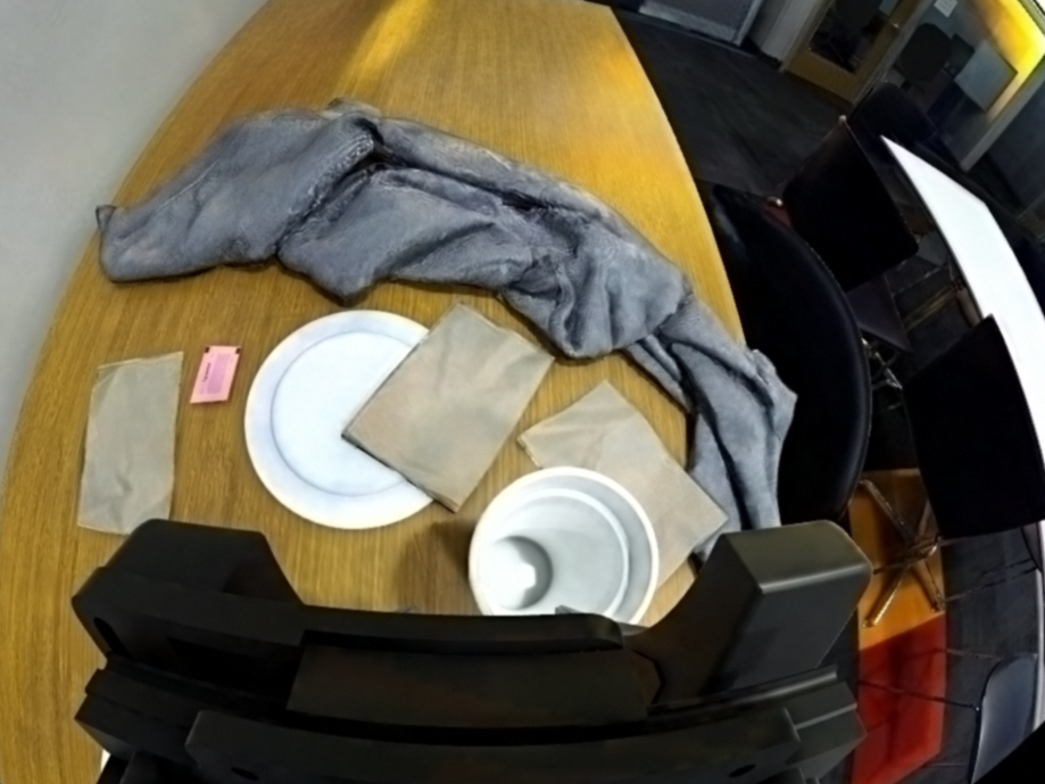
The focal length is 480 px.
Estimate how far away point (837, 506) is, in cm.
39.8
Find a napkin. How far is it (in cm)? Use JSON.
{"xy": [117, 434], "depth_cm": 33.3}
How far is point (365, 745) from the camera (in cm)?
2.7
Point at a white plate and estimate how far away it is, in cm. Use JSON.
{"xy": [370, 343], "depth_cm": 38.6}
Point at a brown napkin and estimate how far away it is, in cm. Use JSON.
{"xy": [482, 398], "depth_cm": 38.4}
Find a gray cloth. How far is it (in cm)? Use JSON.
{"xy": [439, 234], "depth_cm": 39.5}
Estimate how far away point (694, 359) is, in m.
0.394
